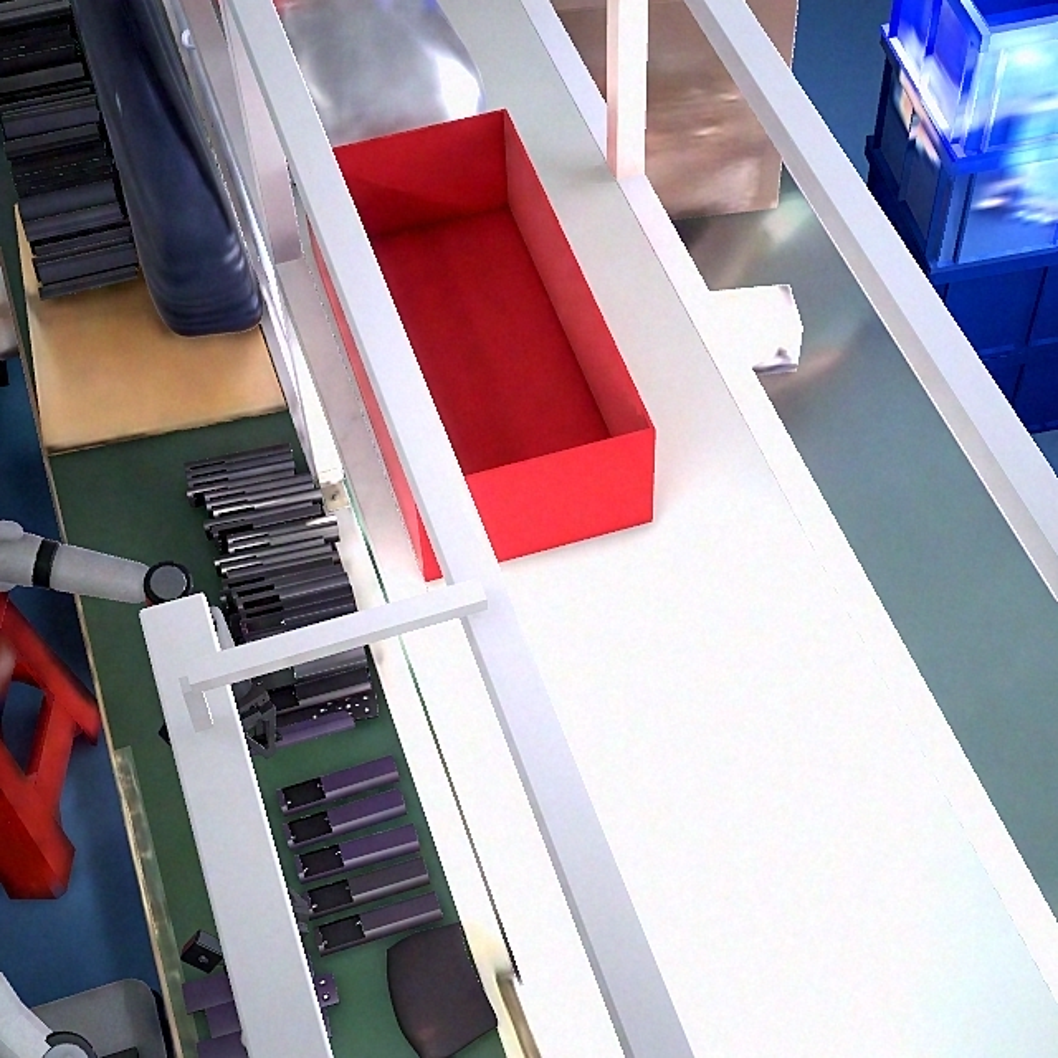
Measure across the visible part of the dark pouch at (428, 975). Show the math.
Actual span ≈ 17.1 cm
Opposite edges: (412, 934), (459, 1051)
Span in pixels = sqrt((459 - 412)^2 + (1051 - 934)^2) = 126 px
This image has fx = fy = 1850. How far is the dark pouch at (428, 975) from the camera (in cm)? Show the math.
Depth = focal length * actual span / span in pixels = 1850 * 17.1 / 126 = 251.1 cm
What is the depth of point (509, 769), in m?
2.031
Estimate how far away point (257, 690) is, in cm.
244.7
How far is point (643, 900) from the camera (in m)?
1.932
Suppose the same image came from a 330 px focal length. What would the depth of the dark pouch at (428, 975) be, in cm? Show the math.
Depth = focal length * actual span / span in pixels = 330 * 17.1 / 126 = 44.8 cm
